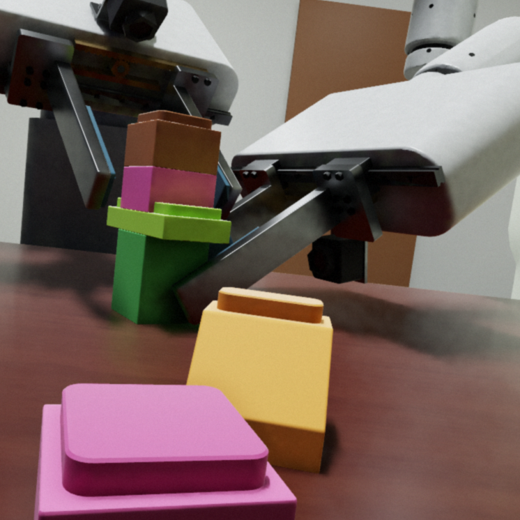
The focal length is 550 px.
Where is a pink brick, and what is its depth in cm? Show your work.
Pixel: (174, 185)
Opposite edges: (122, 186), (214, 195)
Span in the image = √((214 − 122)² + (195 − 186)²) = 92 px
True span ≈ 4.3 cm
Depth = focal length × true span ÷ span in the image = 550 × 4.3 ÷ 92 = 25.7 cm
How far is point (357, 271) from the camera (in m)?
0.303
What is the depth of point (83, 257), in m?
0.444
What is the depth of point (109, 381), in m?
0.161
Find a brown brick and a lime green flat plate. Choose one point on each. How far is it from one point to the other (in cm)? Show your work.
Brown brick: at (159, 148), depth ≈ 22.9 cm
Lime green flat plate: at (157, 226), depth ≈ 22.2 cm
Offset in the image plane ≈ 3.3 cm
Depth offset = 22.9 − 22.2 = 0.7 cm
Straight-line distance = √(offset in the image plane² + depth offset²) = √(3.3² + 0.7²) = 3.4 cm
